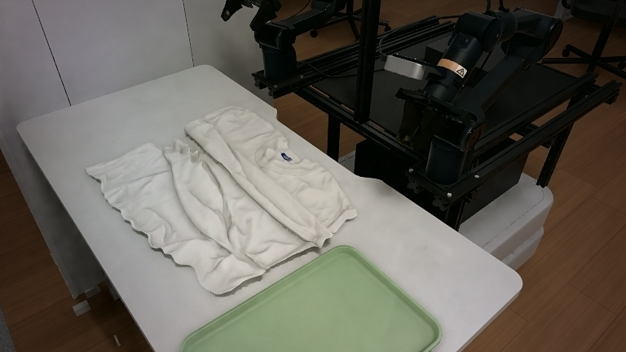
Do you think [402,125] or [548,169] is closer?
[402,125]

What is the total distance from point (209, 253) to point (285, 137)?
1.391 feet

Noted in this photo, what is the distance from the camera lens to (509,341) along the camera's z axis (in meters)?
1.601

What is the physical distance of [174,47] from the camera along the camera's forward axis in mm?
1476

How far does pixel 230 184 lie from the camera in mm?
1059

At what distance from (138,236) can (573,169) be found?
218.8 centimetres

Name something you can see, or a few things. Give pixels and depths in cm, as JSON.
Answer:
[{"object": "white garment", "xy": [268, 211], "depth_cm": 97.7}]

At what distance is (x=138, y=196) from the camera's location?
1.031 metres

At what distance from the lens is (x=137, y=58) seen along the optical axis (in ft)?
4.636

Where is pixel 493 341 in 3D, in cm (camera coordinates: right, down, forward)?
(62.0, 56.9, 160.0)

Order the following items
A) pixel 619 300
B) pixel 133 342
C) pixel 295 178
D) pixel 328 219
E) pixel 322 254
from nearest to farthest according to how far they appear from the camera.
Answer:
pixel 322 254, pixel 328 219, pixel 295 178, pixel 133 342, pixel 619 300

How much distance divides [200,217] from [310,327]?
331 millimetres

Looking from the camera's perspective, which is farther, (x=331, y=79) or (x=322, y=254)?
(x=331, y=79)

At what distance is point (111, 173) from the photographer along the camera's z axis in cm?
110.0

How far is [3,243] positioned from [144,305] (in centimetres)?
148.9

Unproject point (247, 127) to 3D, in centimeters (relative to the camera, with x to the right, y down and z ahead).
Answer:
(-17.6, -13.0, 124.9)

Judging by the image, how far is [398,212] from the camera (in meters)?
1.009

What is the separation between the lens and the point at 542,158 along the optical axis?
7.942 feet
